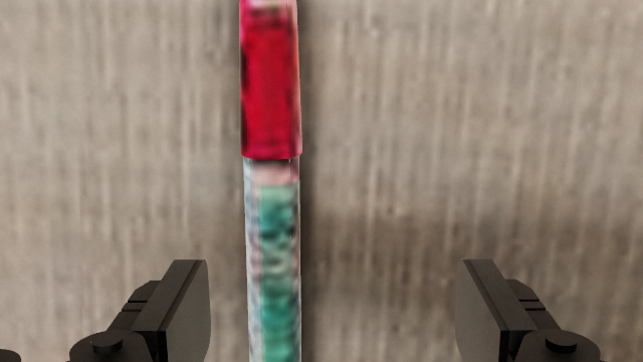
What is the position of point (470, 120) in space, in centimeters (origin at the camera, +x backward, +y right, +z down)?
(-19.1, 4.3, -1.8)

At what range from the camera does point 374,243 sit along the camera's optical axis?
200 millimetres

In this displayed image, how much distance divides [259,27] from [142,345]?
0.298 ft

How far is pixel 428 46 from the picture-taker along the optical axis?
186mm

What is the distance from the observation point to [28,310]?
206 millimetres

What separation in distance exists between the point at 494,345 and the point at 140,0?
0.432 feet

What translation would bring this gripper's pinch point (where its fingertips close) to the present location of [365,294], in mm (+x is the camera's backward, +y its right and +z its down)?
(-52, 11, 7)

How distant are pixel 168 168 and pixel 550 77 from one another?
11.4 cm

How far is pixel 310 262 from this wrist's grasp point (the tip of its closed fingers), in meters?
0.050

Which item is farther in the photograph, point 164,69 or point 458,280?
point 164,69

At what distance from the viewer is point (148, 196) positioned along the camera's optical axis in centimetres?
19.7

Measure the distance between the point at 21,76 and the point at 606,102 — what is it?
0.553ft

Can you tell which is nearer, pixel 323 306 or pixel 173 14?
pixel 173 14

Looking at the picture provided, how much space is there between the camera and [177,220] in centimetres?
19.9

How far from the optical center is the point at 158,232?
0.655ft

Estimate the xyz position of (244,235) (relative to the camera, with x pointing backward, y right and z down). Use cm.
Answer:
(-20.0, -2.3, 1.7)

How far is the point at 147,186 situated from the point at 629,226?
0.477 ft

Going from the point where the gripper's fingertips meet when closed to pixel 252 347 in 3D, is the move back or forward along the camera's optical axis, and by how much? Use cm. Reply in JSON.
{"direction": "forward", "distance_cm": 4.2}

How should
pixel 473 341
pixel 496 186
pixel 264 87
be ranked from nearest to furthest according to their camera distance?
pixel 473 341, pixel 264 87, pixel 496 186

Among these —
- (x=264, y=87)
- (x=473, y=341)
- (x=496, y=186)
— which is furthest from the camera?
(x=496, y=186)

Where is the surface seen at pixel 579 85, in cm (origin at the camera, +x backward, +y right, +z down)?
(-18.8, 7.4, -2.7)

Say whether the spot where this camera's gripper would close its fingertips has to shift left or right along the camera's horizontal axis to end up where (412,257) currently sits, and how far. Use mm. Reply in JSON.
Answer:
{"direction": "right", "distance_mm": 25}

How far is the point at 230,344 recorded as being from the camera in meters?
0.208

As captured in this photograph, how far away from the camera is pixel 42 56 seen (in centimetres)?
18.7

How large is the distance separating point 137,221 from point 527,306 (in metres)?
0.119

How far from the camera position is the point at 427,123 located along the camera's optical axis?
191 millimetres

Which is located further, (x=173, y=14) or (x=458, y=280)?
(x=173, y=14)
